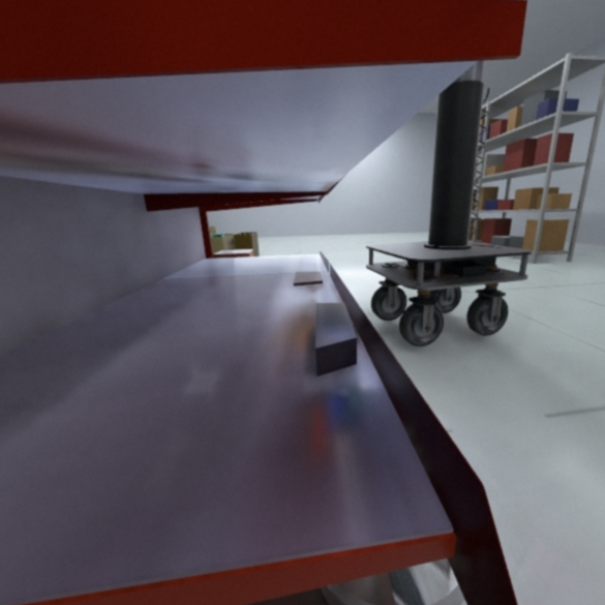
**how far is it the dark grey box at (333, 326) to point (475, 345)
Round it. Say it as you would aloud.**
ninety centimetres

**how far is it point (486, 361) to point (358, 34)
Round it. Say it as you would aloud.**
one hundred ten centimetres

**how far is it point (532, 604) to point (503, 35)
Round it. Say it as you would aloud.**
sixty-five centimetres

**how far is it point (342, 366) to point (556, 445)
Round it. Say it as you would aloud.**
sixty-two centimetres

